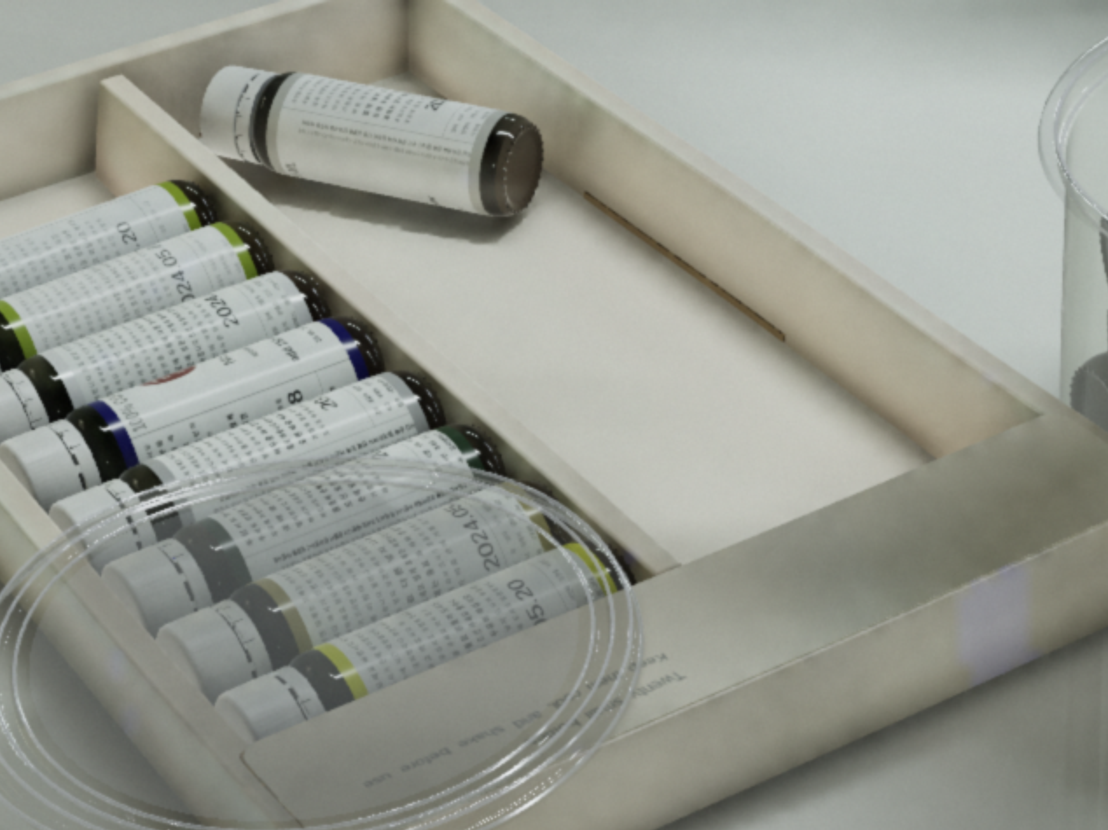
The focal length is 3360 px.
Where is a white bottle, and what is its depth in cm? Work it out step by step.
Position in the image: (416, 128)
Endpoints: (253, 114), (541, 172)
Span in pixels = √((541 - 253)² + (172 - 114)²) = 294 px
Actual span ≈ 6.8 cm
Distance = focal length · actual span / span in pixels = 3360 · 6.8 / 294 = 77.7 cm
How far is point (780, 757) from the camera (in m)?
0.594
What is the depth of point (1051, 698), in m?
0.613
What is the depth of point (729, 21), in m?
0.845
